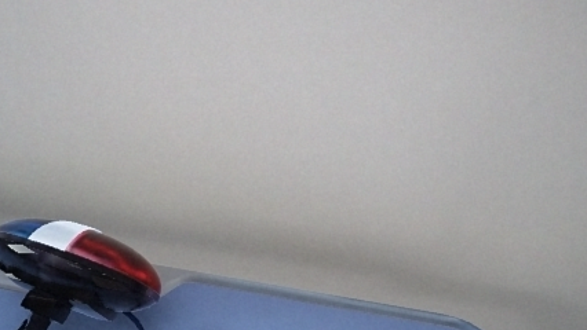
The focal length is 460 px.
Prompt: Given 50cm, is point (x=91, y=312) nearer the camera than that? Write 1 for yes and 0 for no.
Response: 1

Prompt: How far is point (x=83, y=305) from where the picture was taken? Answer in cm. A rough figure will do. Leave out the unit.
Response: 22

Prompt: How far from the camera would you say point (x=33, y=253) is? Answer in cm. A rough figure will do. Leave out the unit.
Response: 23

Prompt: What's the distance from my viewpoint to point (x=94, y=300)? Answer in cm. A rough figure will do. Leave out the unit.
Response: 22

Prompt: How far from the camera would you say point (x=87, y=253) is? Answer in cm. A rough figure will do. Leave out the unit.
Response: 23

Prompt: How far away does point (x=106, y=242) sit from the point where this was shot? Answer in cm. A rough figure will do. Leave out the unit.
Response: 24

Prompt: Say how far point (x=94, y=300) is from point (x=69, y=227). Answer in cm. A rough figure will do. Leave out the unit.
Response: 4

